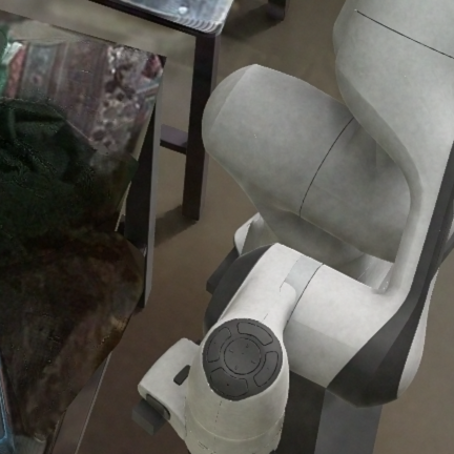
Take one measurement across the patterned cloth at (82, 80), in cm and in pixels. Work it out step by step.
Actual span ~ 14.5 cm
Edge pixels: (10, 47), (139, 106)
Span in the image = sqrt((139 - 10)**2 + (106 - 47)**2) = 142 px
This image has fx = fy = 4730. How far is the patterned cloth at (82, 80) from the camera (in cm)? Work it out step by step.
Depth = focal length * actual span / span in the image = 4730 * 14.5 / 142 = 483.0 cm
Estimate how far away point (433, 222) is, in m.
4.072
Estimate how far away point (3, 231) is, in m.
4.707
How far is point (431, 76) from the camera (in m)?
4.048
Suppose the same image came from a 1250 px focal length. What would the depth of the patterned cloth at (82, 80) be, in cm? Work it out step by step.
Depth = focal length * actual span / span in the image = 1250 * 14.5 / 142 = 127.6 cm
